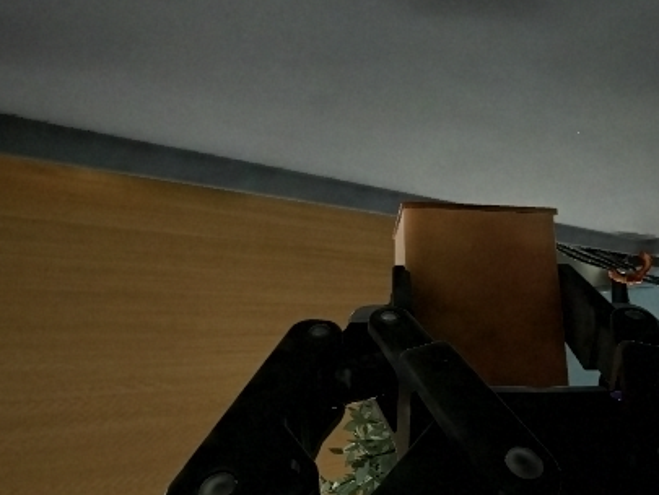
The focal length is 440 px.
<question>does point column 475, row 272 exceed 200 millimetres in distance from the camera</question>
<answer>nope</answer>
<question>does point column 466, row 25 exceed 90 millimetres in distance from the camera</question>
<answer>yep</answer>
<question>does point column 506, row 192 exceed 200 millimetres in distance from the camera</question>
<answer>yep</answer>
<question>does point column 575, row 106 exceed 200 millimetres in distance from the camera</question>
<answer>yep</answer>
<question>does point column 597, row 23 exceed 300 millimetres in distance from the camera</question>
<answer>nope</answer>
